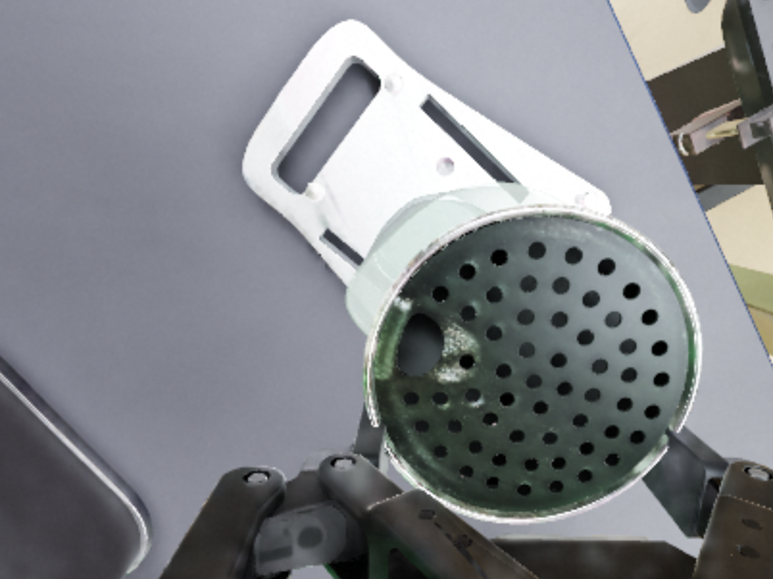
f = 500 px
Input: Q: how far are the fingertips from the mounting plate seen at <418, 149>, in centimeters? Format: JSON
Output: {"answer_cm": 24.0}
